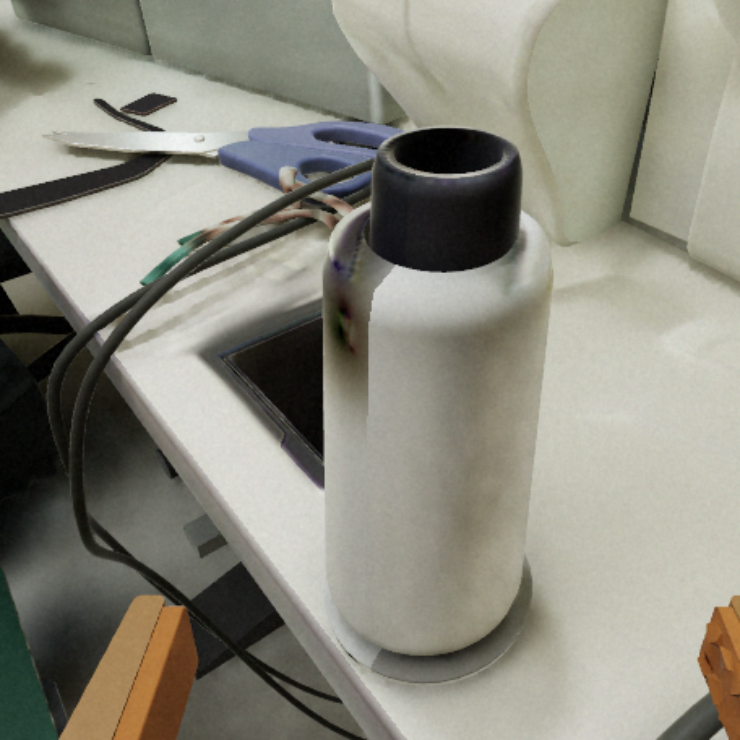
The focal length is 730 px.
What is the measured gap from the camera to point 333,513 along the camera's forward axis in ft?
0.529

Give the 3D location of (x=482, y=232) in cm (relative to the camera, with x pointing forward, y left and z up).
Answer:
(11.9, -1.9, 2.2)

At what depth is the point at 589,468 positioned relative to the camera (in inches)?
8.90

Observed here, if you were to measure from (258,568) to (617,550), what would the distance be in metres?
0.104

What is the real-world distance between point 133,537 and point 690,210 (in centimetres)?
104.4

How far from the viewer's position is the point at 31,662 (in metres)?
0.745

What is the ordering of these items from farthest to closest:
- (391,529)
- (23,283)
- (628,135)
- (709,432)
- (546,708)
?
1. (23,283)
2. (628,135)
3. (709,432)
4. (546,708)
5. (391,529)

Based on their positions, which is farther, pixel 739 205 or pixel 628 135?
pixel 628 135

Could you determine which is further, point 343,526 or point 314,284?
point 314,284

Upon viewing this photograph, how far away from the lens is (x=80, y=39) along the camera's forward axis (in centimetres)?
59.7

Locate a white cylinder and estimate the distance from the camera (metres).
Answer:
(398,531), 0.147 metres

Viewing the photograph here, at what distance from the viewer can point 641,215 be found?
1.069ft

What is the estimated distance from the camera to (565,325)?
0.284 m

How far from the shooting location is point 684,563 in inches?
7.76

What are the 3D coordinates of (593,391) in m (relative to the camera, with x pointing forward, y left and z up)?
(0.253, -0.079, -0.008)

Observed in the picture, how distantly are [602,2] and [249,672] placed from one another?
0.926 m

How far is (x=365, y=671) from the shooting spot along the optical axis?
0.586 feet

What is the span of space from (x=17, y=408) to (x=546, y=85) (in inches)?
39.41

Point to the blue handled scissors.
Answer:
(247,156)
